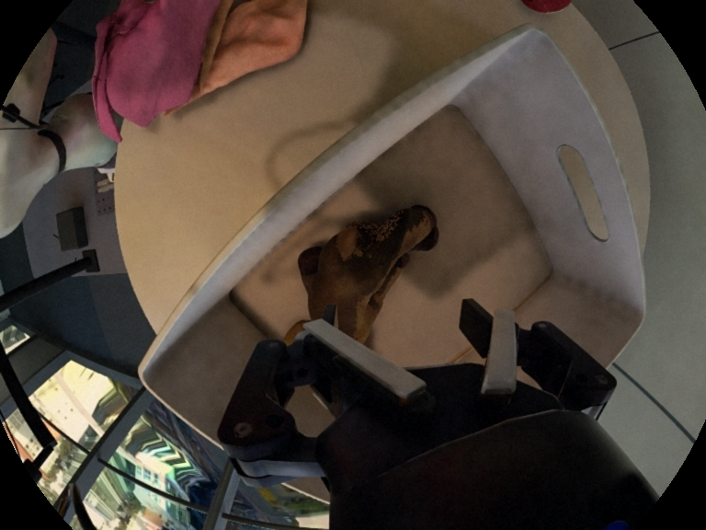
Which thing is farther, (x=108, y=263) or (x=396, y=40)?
(x=108, y=263)

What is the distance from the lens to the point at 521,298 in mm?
303

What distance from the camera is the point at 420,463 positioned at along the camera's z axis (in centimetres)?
3.5

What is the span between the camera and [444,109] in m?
0.238

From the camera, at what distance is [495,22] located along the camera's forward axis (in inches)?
7.93

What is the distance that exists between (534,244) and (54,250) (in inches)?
48.67

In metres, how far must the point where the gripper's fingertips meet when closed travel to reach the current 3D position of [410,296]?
0.134

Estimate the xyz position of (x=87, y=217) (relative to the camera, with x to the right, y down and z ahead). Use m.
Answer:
(-0.720, -0.128, 0.455)

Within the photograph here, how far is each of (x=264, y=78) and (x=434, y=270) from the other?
0.944 feet

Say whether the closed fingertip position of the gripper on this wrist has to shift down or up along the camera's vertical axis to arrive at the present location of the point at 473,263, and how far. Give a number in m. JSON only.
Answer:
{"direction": "up", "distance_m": 0.031}

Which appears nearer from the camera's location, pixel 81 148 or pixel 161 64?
pixel 161 64

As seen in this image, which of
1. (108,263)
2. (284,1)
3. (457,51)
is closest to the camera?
(284,1)

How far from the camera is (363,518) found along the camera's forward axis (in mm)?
31

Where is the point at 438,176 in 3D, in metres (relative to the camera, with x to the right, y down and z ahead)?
(0.091, -0.094, 0.260)

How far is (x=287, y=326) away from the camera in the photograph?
0.307 metres

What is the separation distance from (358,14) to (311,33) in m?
0.060

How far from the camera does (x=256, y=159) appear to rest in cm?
25.5

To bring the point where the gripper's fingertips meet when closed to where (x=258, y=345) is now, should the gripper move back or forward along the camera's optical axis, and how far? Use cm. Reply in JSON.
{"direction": "back", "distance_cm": 6.4}

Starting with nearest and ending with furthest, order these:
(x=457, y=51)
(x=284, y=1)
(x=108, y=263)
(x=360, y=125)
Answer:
(x=360, y=125), (x=284, y=1), (x=457, y=51), (x=108, y=263)

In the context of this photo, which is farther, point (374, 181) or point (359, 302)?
point (374, 181)

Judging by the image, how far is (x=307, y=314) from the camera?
30.2 cm

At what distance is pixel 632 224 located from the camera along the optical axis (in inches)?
4.80

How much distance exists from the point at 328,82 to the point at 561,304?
36.9 centimetres

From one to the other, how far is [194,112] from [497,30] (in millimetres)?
386

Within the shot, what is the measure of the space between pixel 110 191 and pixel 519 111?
0.767 m

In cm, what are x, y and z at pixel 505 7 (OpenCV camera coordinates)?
(20.4, -34.4, 19.1)

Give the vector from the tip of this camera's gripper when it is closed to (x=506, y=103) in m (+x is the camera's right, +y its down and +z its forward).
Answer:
(0.101, -0.167, 0.001)
